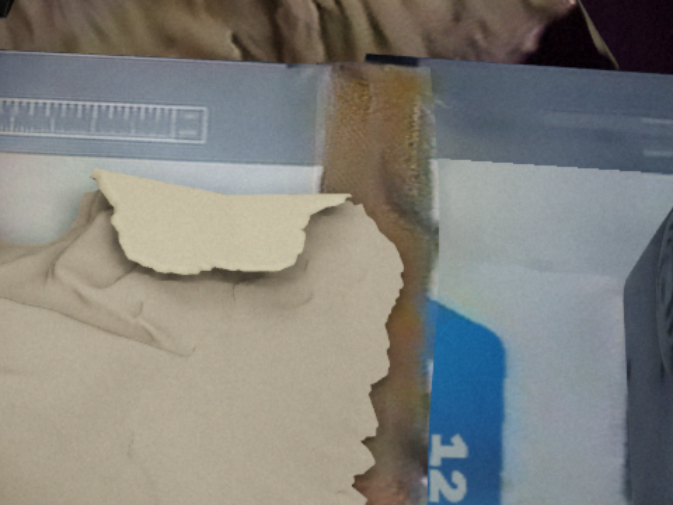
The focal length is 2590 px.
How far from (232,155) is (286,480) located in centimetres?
22.4

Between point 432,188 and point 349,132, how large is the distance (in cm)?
6.4

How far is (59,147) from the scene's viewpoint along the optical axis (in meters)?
1.634

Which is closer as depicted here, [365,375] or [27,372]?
[27,372]

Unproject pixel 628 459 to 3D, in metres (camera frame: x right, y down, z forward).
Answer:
(0.180, 0.127, 1.595)

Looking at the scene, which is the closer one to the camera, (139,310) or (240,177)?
(139,310)

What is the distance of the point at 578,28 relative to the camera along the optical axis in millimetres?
2039

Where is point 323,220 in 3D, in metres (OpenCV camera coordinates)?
(-0.008, -0.020, 1.626)

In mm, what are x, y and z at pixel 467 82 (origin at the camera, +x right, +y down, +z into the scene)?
(85, -110, 1679)

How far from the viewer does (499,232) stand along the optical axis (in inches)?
64.65

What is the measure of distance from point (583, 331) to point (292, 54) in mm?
434

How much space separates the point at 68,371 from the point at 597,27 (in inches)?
46.19

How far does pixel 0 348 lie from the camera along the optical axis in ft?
4.895

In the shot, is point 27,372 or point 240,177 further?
point 240,177

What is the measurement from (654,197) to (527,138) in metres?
0.089

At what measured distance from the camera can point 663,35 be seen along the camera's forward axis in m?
2.560

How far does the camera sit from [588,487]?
158.6 centimetres

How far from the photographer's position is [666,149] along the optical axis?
5.499 ft

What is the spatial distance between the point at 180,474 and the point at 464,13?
62.1cm

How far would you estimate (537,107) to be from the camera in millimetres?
1677

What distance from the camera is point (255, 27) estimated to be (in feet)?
6.415
